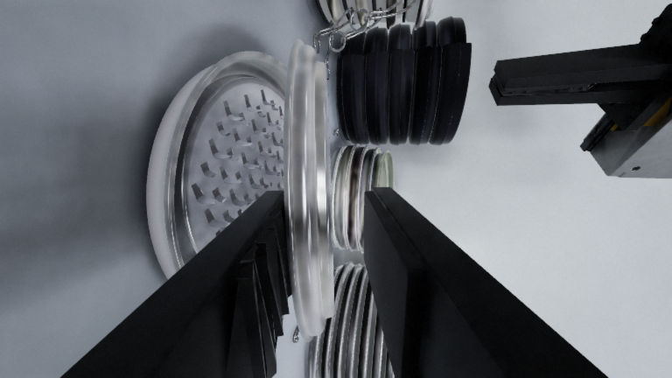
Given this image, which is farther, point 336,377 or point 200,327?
point 336,377

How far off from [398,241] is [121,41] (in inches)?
3.73

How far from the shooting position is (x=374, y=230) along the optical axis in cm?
6.0

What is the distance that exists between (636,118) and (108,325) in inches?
11.04

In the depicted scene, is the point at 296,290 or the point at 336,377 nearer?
the point at 296,290

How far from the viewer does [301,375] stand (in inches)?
8.53

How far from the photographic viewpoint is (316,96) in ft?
0.25

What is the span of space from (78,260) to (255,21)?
0.13 m

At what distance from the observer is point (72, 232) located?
57 mm

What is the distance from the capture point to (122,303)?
0.226 feet

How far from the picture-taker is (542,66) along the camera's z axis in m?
0.14

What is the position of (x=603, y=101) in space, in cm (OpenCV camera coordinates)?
(16.9, -5.5, 14.1)

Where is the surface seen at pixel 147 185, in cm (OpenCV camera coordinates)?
(-6.1, -0.1, 7.2)

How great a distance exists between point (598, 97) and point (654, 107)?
0.03 meters

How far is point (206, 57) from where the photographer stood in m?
0.09

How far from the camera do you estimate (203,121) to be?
3.50 inches

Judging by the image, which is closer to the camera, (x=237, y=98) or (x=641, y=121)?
(x=237, y=98)

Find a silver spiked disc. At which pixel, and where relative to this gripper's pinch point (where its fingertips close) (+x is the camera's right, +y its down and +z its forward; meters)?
(200, 134), offset (-0.051, -0.036, 0.007)

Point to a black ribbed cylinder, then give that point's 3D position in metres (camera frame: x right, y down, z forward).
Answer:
(355,122), at (0.025, -0.085, 0.287)
